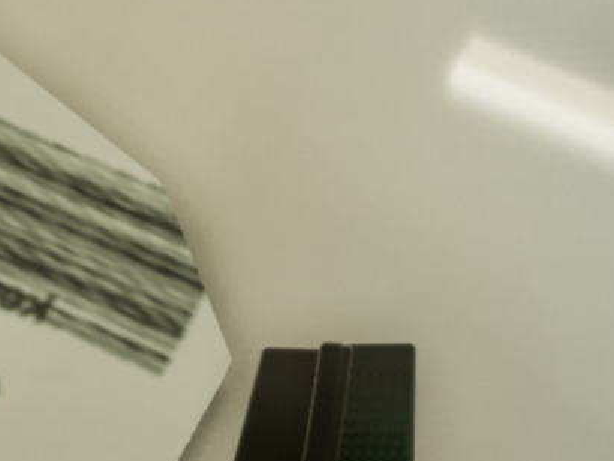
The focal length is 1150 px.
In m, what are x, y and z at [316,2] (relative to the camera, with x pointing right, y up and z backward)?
(0.001, 0.030, -0.153)

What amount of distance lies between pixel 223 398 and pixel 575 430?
0.04 metres

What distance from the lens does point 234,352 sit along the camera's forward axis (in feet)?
0.43

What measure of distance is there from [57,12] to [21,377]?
5.4 cm

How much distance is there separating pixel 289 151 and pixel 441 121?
19mm

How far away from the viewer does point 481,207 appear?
0.14 metres

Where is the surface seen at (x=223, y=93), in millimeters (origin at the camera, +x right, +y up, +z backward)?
(-10, 17, -147)

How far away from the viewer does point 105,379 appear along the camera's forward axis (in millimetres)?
124

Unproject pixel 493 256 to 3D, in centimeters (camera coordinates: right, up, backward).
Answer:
(2.2, -0.3, -13.3)

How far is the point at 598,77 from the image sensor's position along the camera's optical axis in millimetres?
144

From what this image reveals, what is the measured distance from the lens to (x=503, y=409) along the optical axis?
12.4 centimetres

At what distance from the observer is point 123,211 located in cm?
13.3

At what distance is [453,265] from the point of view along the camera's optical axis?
0.13m

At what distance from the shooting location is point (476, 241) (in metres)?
0.13

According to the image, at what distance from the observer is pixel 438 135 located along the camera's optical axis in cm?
14.2

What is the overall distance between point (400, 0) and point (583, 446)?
0.210 feet
